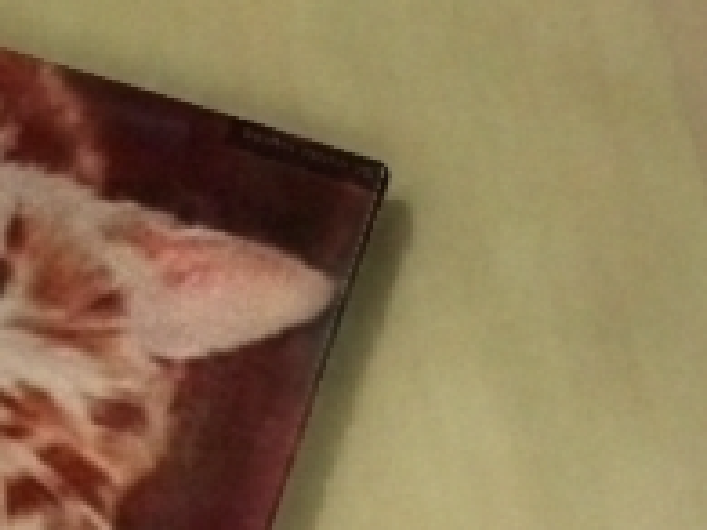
distance between pixel (277,513) and pixel (476,430) (cm): 3.2
lens-to-pixel (679,19) distance (cm): 61.3
pixel (629,9) camera depth (cm): 61.3
depth reading for pixel (277,513) (cm): 57.2
camera depth of pixel (502,499) (cm): 57.6
camera-to-pixel (476,430) distance (cm): 58.0
estimated depth of pixel (690,96) (cm): 60.8
pixel (447,38) distance to camera (cm): 60.9
